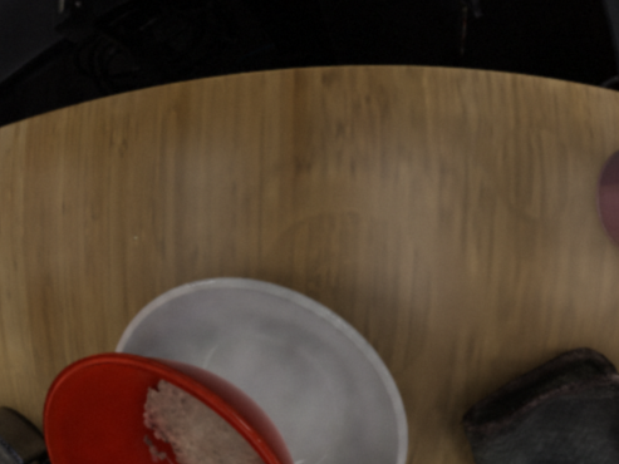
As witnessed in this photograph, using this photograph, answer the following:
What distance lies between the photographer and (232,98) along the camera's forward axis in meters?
0.209

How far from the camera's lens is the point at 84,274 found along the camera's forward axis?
0.235m

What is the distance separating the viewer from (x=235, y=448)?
13.2cm

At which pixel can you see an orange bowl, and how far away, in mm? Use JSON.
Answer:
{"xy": [109, 434], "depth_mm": 140}

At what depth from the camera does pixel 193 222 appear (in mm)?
216

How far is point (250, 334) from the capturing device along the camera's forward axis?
0.668 feet

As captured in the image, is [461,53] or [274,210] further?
[461,53]

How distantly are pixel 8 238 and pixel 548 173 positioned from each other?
38.8 cm

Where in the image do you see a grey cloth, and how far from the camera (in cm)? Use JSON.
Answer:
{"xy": [531, 443], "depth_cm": 16.5}

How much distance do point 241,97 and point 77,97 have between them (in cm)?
131.0

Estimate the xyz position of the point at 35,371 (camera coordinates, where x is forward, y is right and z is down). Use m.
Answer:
(0.252, -0.231, 0.116)

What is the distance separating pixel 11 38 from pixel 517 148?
1.349 feet

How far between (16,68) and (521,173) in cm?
38.8

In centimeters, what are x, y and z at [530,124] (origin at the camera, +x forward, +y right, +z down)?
(17.8, 11.8, -5.8)

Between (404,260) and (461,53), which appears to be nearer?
(404,260)

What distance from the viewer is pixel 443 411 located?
7.45 inches

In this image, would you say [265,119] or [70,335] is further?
[70,335]

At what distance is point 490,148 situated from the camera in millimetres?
183

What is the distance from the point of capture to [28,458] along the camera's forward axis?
0.221 metres
